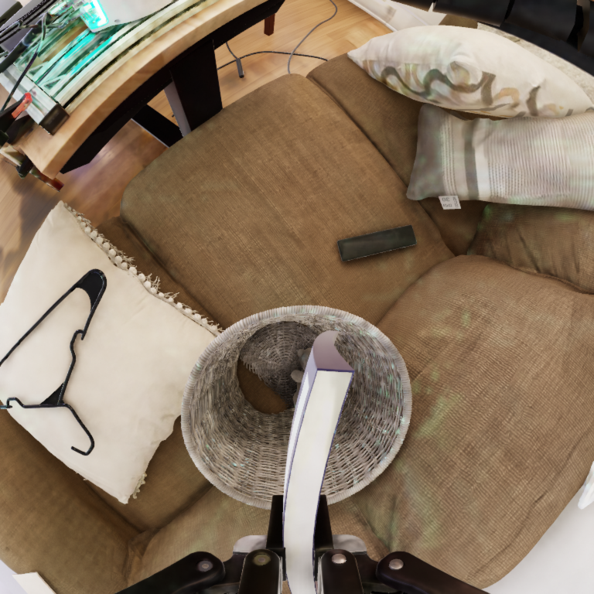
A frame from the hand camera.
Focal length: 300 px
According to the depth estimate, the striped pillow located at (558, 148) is 373 mm from the camera.
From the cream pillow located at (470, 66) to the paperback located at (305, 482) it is 527 mm.
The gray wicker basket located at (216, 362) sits 391 mm from the camera.
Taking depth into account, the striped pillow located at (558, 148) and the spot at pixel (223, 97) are 1173 mm apart.
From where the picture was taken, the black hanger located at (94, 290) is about 392 mm away.
